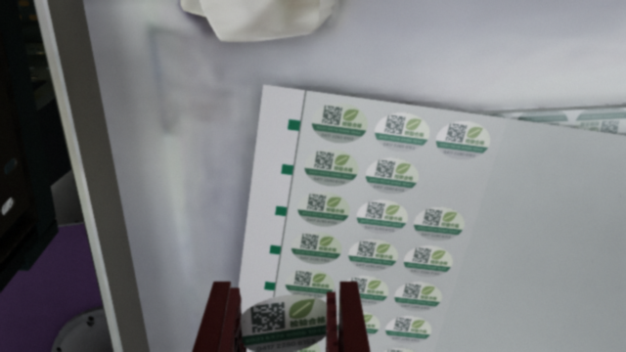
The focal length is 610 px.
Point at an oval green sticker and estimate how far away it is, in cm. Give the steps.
Position in the image: (398, 138)
Edges: (374, 132), (429, 132)
Apparent size = 429 − 374 = 55 px
Actual size ≈ 2.3 cm
Distance from the camera = focal length × actual size / apparent size = 610 × 2.3 / 55 = 25.5 cm
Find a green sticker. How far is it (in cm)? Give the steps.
Position in the image: (437, 221)
Edges: (413, 223), (464, 223)
Apparent size = 464 − 413 = 51 px
Actual size ≈ 2.3 cm
Distance from the camera = focal length × actual size / apparent size = 610 × 2.3 / 51 = 27.5 cm
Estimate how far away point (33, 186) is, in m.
0.451
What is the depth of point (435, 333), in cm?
30.7
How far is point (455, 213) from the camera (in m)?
0.275
